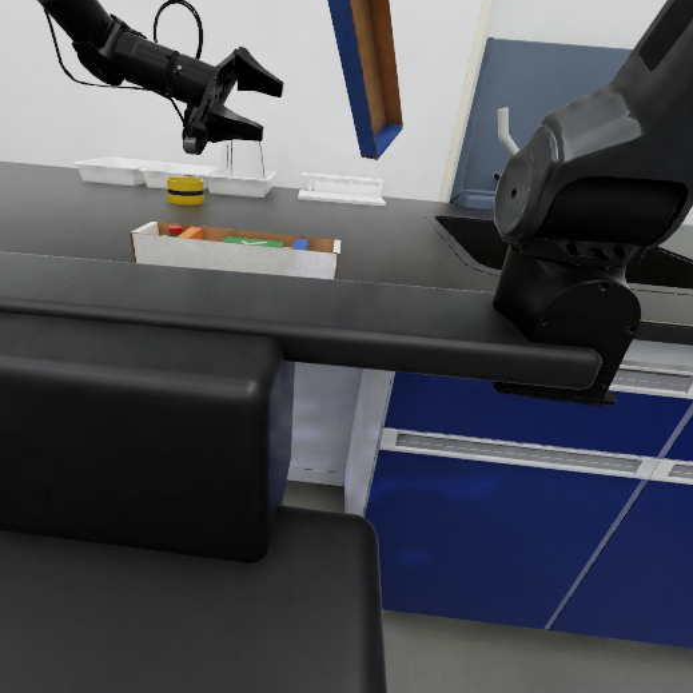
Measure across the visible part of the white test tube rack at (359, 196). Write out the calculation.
True size ≈ 21.1 cm
Edge pixels: (308, 186), (380, 192)
Apparent size = sqrt((380 - 308)^2 + (192 - 186)^2) = 72 px
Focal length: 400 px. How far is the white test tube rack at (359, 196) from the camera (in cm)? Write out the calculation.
Depth = focal length * true size / apparent size = 400 * 21.1 / 72 = 117.2 cm
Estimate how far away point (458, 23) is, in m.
1.03
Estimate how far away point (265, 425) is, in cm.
22.1
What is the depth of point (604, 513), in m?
0.71
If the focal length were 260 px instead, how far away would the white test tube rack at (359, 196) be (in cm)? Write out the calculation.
Depth = focal length * true size / apparent size = 260 * 21.1 / 72 = 76.2 cm
